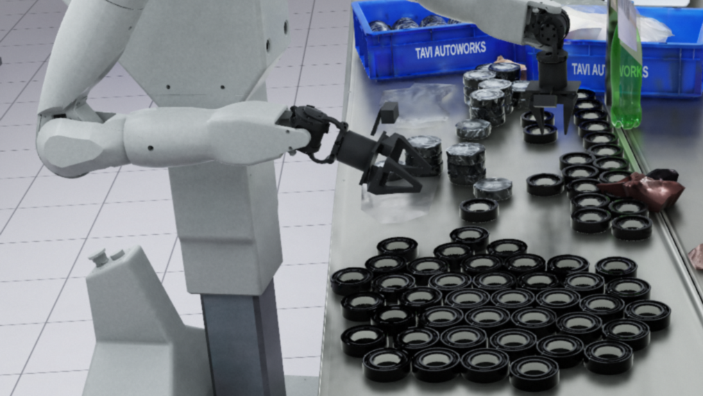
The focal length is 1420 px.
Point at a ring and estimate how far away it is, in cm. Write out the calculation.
Position in the image: (613, 363)
Edge pixels: (583, 357), (632, 357)
Span in the image = 632 - 583 = 49 px
Physical span ≈ 7.2 cm
Depth = focal length * physical span / span in the image = 1420 * 7.2 / 49 = 208.7 cm
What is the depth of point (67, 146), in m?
2.467
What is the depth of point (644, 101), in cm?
320.4
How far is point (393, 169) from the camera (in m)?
2.380
